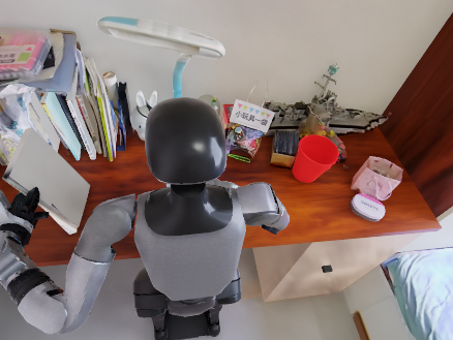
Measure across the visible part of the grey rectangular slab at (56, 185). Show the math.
Real size ≈ 23.0 cm
Edges: (14, 151), (84, 208)
Apparent size = √((84 − 14)² + (208 − 151)²) = 90 px
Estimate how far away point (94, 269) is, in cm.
49.0
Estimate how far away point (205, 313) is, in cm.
142.6
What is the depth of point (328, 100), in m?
1.085
